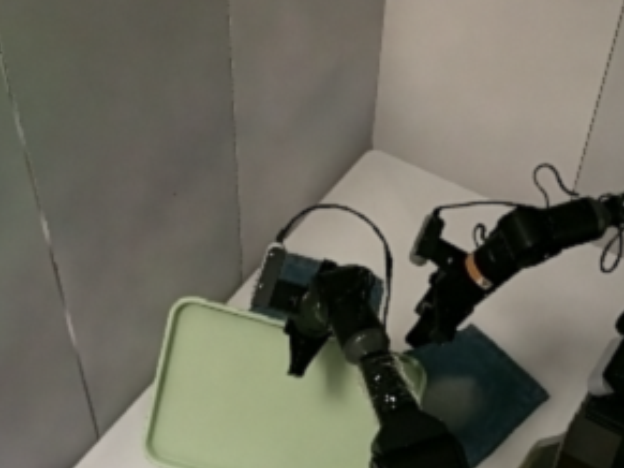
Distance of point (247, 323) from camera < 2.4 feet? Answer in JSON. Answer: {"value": false}
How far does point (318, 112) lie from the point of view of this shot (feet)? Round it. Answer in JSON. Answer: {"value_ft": 7}
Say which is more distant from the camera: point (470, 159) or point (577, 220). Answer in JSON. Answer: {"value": "point (470, 159)"}
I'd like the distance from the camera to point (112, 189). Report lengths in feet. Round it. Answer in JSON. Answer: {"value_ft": 5}
